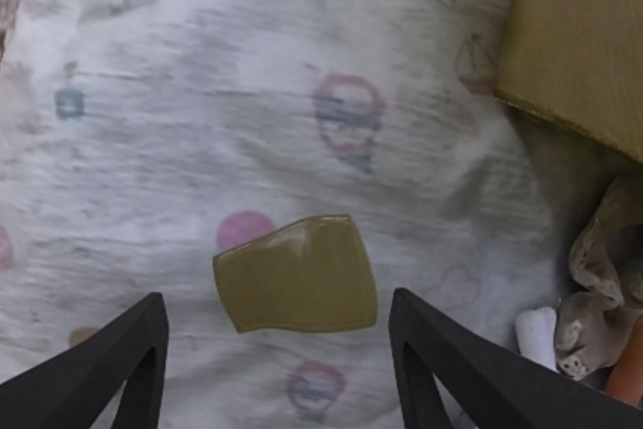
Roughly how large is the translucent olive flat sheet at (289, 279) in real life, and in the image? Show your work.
True span ~ 4.6 cm
Endpoints: (217, 292), (370, 266)
Span in the image = sqrt((370 - 217)**2 + (292 - 266)**2) = 155 px
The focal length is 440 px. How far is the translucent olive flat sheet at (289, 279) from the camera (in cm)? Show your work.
Depth = focal length * true span / span in the image = 440 * 4.6 / 155 = 13.1 cm
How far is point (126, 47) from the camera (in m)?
0.121
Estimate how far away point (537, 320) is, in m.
0.132
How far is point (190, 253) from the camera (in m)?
0.136
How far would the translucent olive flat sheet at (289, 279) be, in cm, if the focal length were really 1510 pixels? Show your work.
Depth = focal length * true span / span in the image = 1510 * 4.6 / 155 = 44.8 cm
